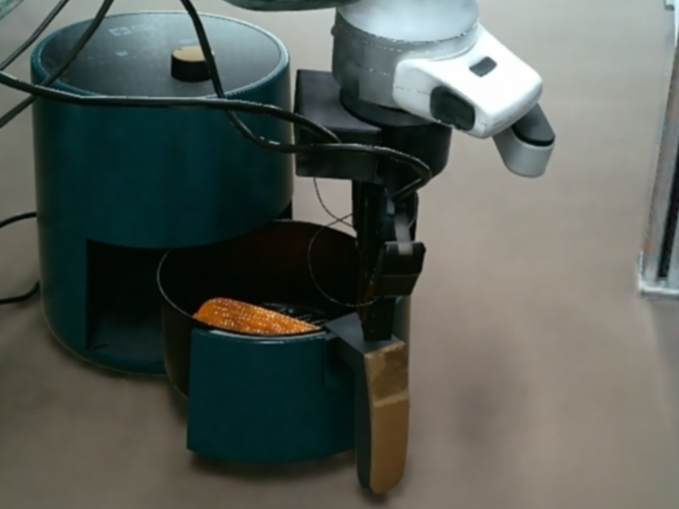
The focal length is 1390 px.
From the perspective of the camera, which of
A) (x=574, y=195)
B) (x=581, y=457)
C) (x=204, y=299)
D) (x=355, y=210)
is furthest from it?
(x=574, y=195)

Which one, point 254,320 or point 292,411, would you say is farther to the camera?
point 254,320

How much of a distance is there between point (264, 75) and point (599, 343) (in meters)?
0.400

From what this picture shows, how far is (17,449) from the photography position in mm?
1105

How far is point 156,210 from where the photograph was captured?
1103mm

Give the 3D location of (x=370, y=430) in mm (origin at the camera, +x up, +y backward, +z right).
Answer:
(-128, -1014, 23)

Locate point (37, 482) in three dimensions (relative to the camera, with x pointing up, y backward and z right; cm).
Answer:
(-17.4, -107.0, -23.0)

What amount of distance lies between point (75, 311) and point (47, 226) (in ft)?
0.246

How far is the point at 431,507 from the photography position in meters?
1.057

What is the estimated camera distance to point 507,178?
1.559 m

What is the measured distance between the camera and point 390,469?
1.039 meters

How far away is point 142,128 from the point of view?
1.072 metres

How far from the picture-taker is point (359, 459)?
3.413 ft

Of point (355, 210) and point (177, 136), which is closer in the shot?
point (355, 210)

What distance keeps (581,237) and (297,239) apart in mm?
386

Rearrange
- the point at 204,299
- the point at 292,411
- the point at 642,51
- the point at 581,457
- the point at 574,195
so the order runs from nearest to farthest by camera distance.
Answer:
the point at 292,411 < the point at 581,457 < the point at 204,299 < the point at 574,195 < the point at 642,51

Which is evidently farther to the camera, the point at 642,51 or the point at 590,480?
the point at 642,51

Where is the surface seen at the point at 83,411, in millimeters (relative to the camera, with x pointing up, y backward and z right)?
(-129, -1151, -210)

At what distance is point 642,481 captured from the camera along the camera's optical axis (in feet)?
3.578

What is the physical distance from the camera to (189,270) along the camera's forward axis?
1.163 m

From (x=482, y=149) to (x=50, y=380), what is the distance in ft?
2.107

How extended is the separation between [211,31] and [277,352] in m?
0.333

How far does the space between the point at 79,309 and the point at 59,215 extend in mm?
83
